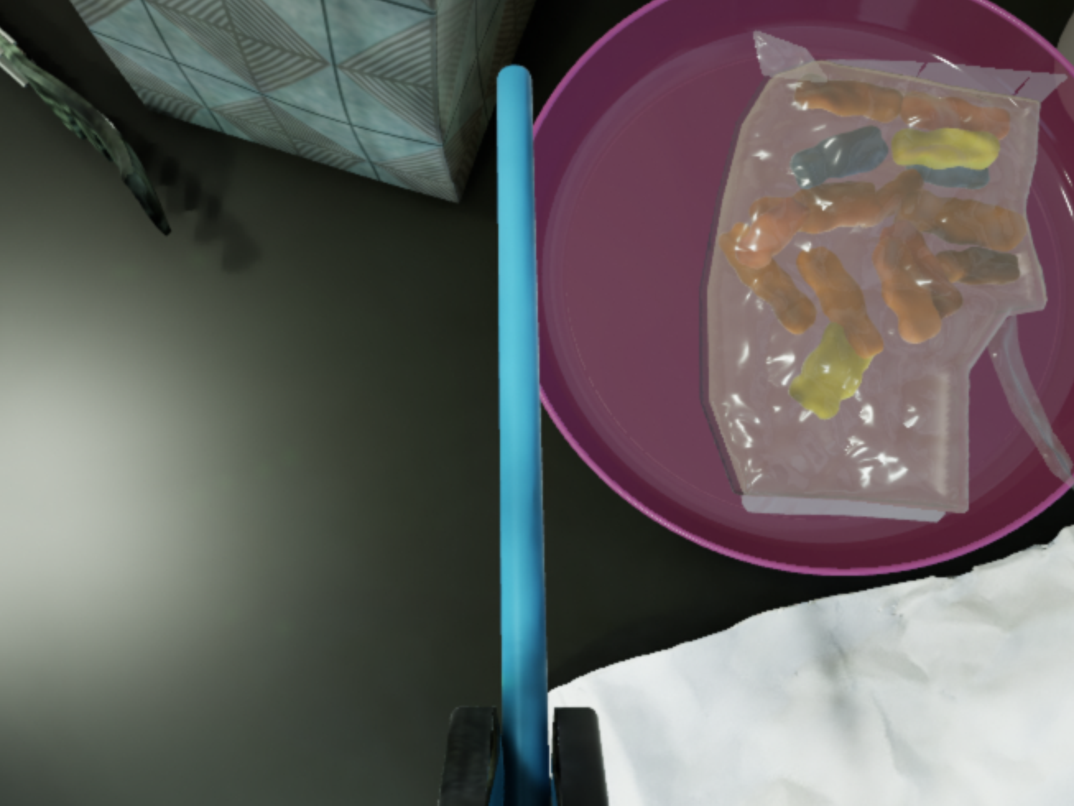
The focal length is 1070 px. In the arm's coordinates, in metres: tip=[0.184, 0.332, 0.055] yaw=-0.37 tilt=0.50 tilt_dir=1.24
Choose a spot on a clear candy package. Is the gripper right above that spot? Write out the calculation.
Clear candy package: at (875, 282)
Spot straight below the gripper: (537, 728)
Offset right in the image ≈ 0.097 m
Offset up in the image ≈ 0.124 m
Image right, in the arm's axes = (cos(yaw), sin(yaw)) = (cos(-0.37), sin(-0.37)) = (0.932, -0.362)
Image up, in the arm's axes = (-sin(yaw), cos(yaw)) = (0.362, 0.932)
Move = offset right × image right + offset up × image up = 0.097 × (0.932, -0.362) + 0.124 × (0.362, 0.932) = (0.135, 0.080) m
Target = tip + move = (0.184, 0.332) + (0.135, 0.080) = (0.319, 0.412) m
Length of the move = √(0.135² + 0.080²) = 0.157 m
Lined up (within 0.02 m)? 0.157 ≥ 0.02, so no
